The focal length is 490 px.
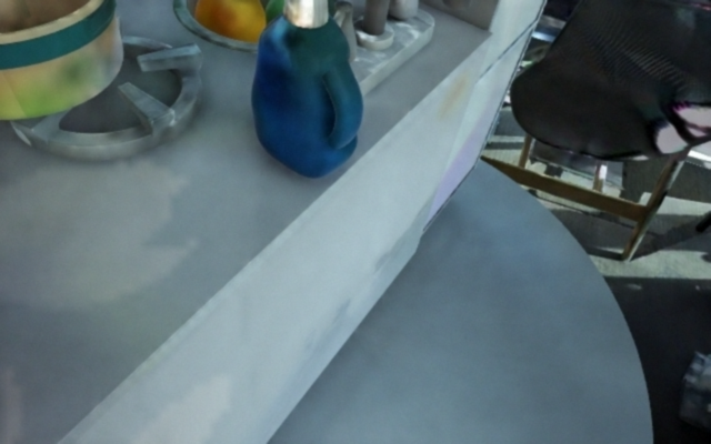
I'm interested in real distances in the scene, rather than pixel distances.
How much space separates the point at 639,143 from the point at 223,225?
1.70m

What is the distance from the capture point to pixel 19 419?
8.65 inches

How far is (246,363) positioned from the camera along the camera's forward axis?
0.37 metres

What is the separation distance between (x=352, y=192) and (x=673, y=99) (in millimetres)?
1330

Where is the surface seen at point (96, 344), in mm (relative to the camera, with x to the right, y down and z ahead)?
(-130, 62, 245)

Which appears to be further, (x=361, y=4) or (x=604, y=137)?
(x=604, y=137)

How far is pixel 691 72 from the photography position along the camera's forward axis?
4.089ft

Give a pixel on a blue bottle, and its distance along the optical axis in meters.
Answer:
[302,100], 0.281 meters

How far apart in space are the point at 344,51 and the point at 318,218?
119 mm

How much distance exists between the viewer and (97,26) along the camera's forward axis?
0.942 feet

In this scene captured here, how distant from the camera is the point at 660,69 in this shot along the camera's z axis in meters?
1.26

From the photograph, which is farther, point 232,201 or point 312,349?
point 312,349

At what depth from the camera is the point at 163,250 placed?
0.932 feet

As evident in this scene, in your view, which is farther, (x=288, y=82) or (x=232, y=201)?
(x=232, y=201)

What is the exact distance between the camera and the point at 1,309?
0.823 feet

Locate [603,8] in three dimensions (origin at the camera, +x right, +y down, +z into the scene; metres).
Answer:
(0.598, -0.515, 1.173)

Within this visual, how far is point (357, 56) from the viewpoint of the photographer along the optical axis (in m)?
0.40

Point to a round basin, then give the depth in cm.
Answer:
(187, 13), 44.1 cm

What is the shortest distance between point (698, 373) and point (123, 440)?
1.87 m
